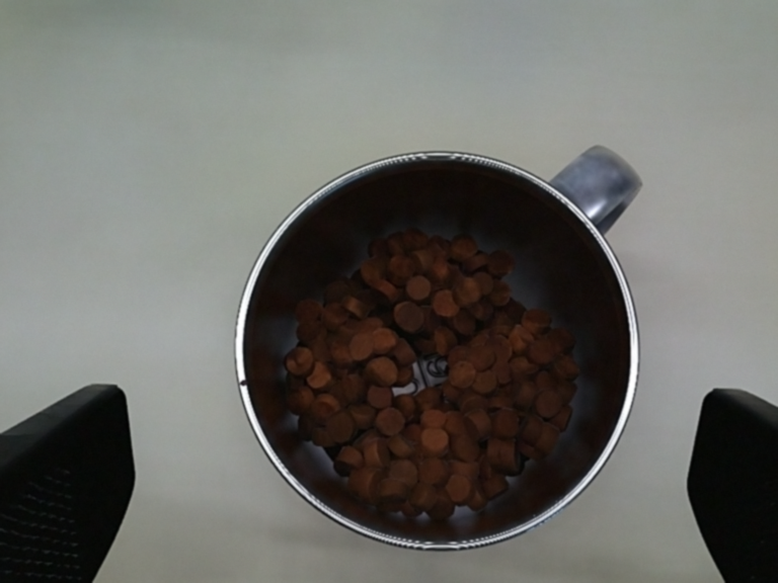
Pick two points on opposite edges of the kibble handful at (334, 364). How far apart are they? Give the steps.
Real span ≈ 3.2 cm
Edge pixels: (291, 412), (378, 318)
Apparent span = √((378 - 291)² + (412 - 318)²) = 128 px
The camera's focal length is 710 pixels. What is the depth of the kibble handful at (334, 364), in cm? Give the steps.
Distance from the camera = focal length × real span / apparent span = 710 × 3.2 / 128 = 17.8 cm
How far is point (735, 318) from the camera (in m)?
0.227
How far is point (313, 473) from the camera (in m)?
0.160
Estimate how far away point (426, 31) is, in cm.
25.3
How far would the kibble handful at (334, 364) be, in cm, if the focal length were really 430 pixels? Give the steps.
Distance from the camera = focal length × real span / apparent span = 430 × 3.2 / 128 = 10.8 cm
